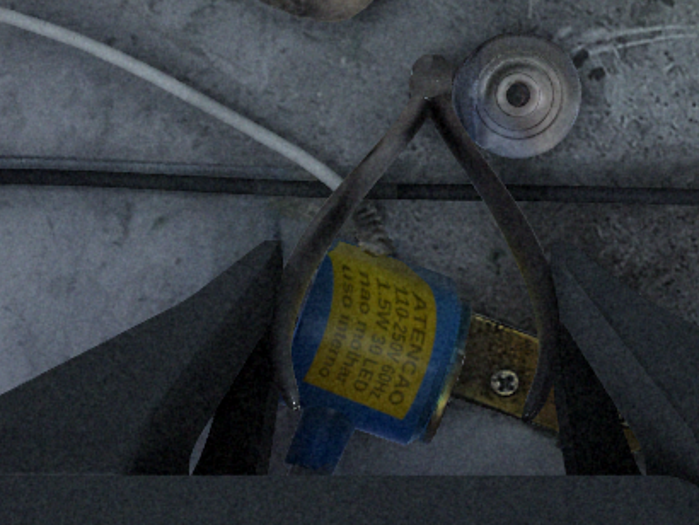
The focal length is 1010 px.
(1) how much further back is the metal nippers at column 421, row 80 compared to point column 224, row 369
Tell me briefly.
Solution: It's 8.5 centimetres farther away.
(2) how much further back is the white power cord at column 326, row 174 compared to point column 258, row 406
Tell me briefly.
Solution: It's 8.6 centimetres farther away.
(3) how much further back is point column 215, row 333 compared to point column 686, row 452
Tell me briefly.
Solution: It's 2.6 centimetres farther away.
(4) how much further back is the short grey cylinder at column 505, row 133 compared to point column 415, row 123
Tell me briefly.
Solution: It's 4.1 centimetres farther away.
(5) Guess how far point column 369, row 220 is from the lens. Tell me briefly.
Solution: 23.5 centimetres.
